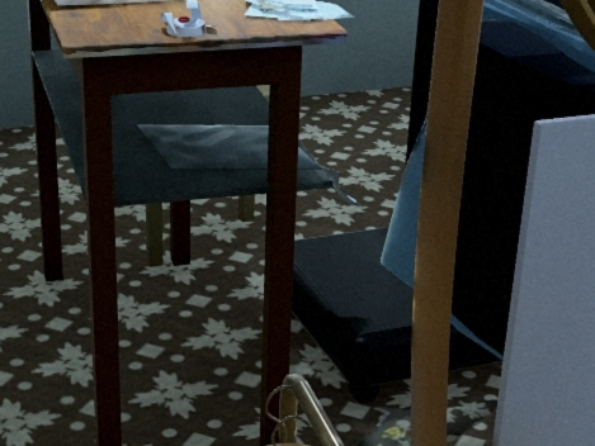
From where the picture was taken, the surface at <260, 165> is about 2.68 m away.
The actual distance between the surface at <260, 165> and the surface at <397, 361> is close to 0.62 m.
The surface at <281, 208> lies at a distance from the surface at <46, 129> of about 1.08 m.
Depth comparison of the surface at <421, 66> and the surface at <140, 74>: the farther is the surface at <421, 66>.
